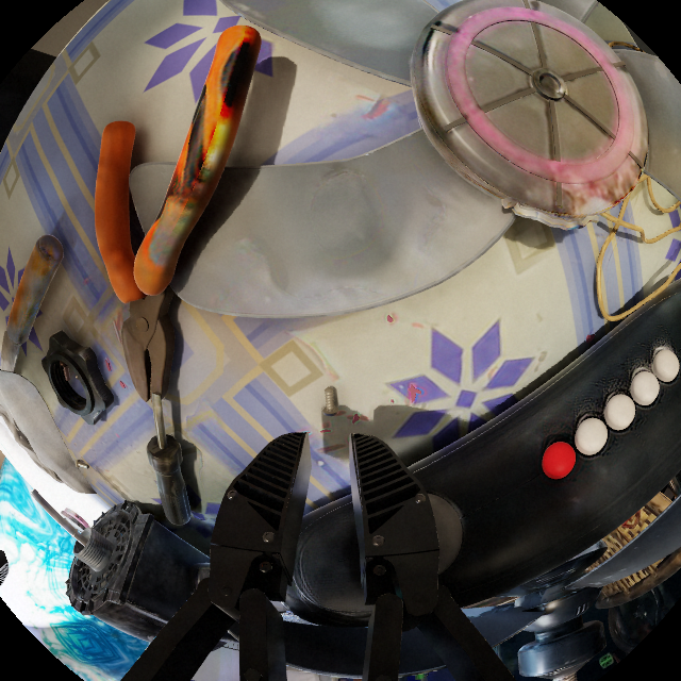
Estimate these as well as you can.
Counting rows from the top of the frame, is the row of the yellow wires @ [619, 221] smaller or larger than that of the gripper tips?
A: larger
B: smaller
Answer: B
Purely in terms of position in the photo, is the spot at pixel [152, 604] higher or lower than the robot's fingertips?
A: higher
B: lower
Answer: B
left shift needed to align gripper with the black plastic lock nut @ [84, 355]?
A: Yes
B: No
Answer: A
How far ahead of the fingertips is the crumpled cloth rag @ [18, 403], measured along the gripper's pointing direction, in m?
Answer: 0.013 m.
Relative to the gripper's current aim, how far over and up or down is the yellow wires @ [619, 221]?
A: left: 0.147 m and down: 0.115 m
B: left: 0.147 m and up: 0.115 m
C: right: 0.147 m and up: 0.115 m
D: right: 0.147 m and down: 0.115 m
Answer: C
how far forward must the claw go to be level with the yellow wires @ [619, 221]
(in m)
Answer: 0.010 m.
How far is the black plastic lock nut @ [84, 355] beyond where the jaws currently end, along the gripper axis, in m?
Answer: 0.020 m.
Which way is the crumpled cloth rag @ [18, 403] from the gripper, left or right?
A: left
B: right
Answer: A
